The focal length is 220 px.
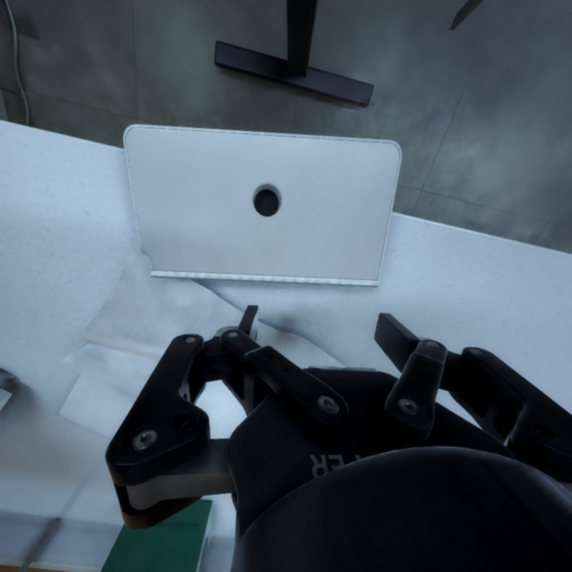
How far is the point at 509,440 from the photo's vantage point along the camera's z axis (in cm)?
7.4

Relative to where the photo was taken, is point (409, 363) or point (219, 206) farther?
point (219, 206)

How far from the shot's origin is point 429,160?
0.906 metres

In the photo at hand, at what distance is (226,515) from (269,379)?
47.0 centimetres

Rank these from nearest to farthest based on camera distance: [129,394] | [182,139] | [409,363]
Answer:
[409,363]
[182,139]
[129,394]

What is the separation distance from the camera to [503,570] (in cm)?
2.3

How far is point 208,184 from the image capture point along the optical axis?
14.8 cm

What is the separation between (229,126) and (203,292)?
934mm

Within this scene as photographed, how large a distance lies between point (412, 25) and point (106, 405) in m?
1.284

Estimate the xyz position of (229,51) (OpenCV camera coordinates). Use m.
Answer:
(-0.188, -0.782, 0.749)

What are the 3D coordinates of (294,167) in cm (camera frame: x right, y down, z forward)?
(0.6, -7.7, 14.5)

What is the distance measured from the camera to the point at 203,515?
33.8 centimetres

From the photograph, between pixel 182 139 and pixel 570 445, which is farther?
pixel 182 139

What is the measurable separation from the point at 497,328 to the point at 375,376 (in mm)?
215

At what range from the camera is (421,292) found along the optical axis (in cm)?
20.5

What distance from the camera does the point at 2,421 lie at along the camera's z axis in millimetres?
287

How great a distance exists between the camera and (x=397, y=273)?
0.650 ft
